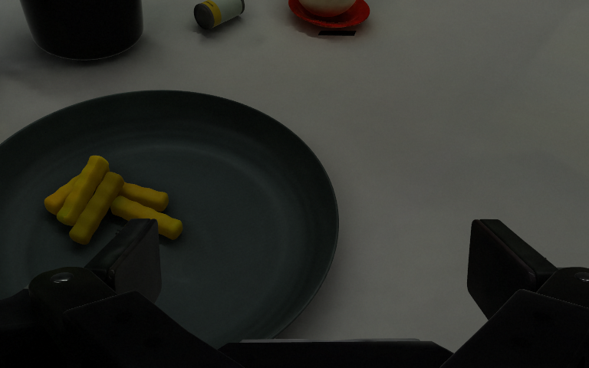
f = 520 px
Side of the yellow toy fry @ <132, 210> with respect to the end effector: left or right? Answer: left
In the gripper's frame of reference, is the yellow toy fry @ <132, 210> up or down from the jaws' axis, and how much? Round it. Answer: down: 5 cm
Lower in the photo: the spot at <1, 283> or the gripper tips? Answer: the spot at <1, 283>
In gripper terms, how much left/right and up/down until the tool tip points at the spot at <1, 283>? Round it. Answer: left: 19 cm / down: 9 cm
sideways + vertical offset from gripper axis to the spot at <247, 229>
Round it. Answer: left: 4 cm / down: 7 cm
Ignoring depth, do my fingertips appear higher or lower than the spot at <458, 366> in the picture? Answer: higher
